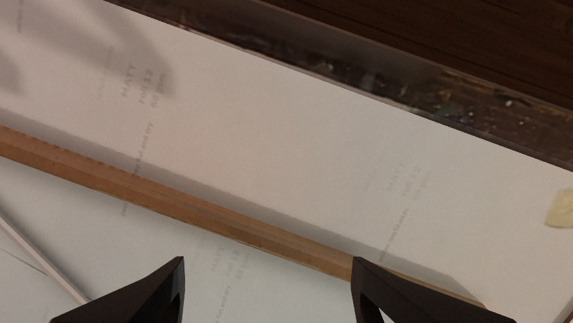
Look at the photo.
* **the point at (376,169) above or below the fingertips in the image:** above
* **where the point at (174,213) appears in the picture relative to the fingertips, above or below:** above
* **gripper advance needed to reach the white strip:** 2.1in
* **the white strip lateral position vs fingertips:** left: 3.9in
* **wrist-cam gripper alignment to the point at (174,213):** left: 1.6in, then up: 0.1in
